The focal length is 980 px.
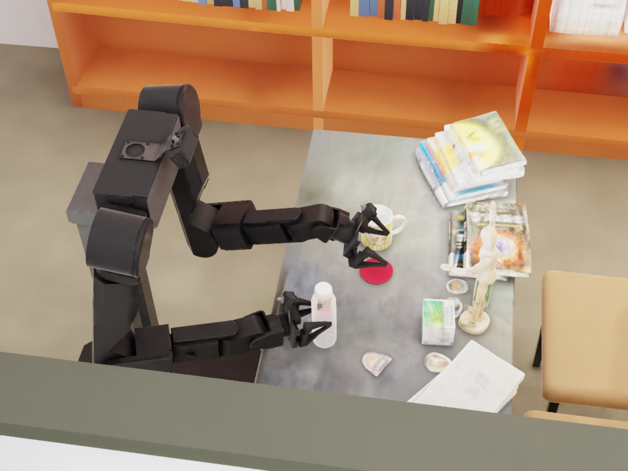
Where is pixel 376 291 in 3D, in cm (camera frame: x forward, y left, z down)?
(249.6, -15.8, 14.2)

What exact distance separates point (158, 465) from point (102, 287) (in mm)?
389

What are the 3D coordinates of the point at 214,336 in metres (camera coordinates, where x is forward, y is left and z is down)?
(2.193, 0.221, 0.225)

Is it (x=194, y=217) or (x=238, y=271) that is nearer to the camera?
(x=194, y=217)

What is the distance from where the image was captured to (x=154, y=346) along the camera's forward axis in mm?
2163

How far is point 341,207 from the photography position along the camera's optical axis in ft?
8.857

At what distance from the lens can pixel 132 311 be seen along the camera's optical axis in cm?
205.1

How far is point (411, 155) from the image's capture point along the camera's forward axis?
9.303ft

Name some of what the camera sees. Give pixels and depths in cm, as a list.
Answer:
- pale yellow book (500, 150): 268.3 cm
- translucent bottle (317, 309): 224.8 cm

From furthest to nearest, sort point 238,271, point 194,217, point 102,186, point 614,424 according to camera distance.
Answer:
point 238,271
point 614,424
point 194,217
point 102,186

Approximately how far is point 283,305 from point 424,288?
1.368 feet

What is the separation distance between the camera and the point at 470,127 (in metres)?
2.744

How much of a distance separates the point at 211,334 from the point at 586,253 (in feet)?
6.024

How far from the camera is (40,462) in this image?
6.092 feet

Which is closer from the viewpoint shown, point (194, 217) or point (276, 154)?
point (194, 217)

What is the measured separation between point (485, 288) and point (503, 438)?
24.58 inches

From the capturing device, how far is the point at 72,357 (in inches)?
129.70

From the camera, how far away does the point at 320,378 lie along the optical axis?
2.320 m
